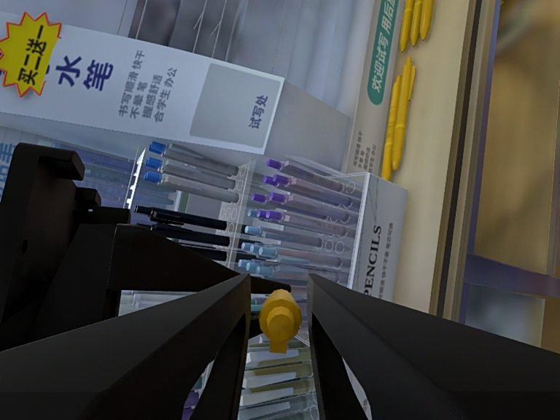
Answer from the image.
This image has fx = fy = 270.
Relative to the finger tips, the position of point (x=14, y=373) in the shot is lower.
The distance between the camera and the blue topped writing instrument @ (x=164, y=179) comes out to 25.2 centimetres.
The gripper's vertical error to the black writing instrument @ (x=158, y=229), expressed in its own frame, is 3.0 centimetres down.
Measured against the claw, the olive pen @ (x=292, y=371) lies right.
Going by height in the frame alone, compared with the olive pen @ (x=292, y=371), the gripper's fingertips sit higher.
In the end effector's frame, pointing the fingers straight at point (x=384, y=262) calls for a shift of 10.8 centimetres to the right and 7.4 centimetres down.
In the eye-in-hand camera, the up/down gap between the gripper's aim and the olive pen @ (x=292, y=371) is 16.7 centimetres down.
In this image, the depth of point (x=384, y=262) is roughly 28.3 centimetres.
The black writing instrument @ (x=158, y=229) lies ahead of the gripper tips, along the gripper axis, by 14.9 centimetres.
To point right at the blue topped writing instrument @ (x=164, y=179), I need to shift 10.6 centimetres to the left and 1.4 centimetres up.
